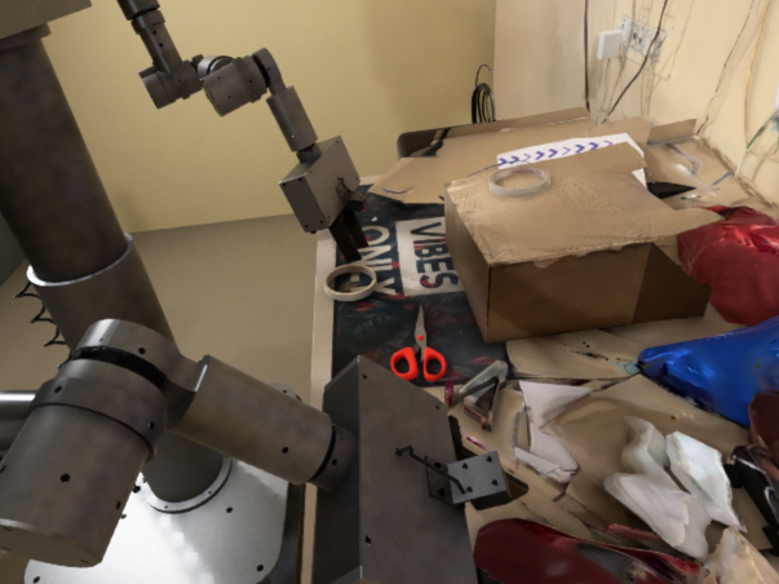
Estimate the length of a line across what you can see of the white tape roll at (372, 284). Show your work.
Real size ≈ 8.6 cm
Edges: (324, 287), (375, 278)
Size in pixels = √((375 − 324)² + (287 − 278)²) = 52 px
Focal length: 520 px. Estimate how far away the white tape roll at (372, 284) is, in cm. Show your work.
Depth = focal length × real size ÷ size in pixels = 520 × 8.6 ÷ 52 = 86.0 cm
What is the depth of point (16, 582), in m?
1.266
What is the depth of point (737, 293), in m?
0.656
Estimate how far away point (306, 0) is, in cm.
213.7
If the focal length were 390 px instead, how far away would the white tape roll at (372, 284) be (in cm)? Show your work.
Depth = focal length × real size ÷ size in pixels = 390 × 8.6 ÷ 52 = 64.5 cm
